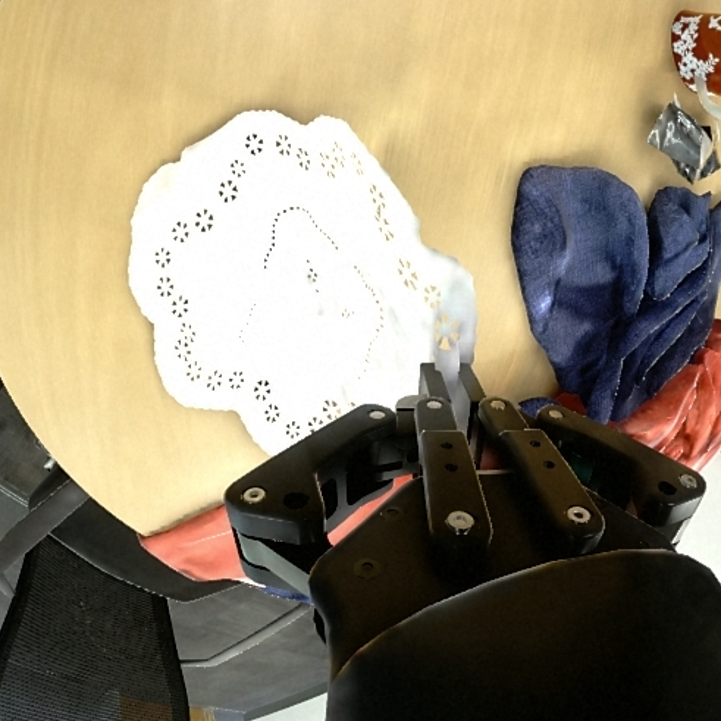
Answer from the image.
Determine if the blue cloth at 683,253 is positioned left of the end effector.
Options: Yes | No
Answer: No
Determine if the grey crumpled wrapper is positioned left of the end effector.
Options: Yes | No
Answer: No
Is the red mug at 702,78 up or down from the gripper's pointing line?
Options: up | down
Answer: up
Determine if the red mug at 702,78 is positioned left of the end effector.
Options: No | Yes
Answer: No
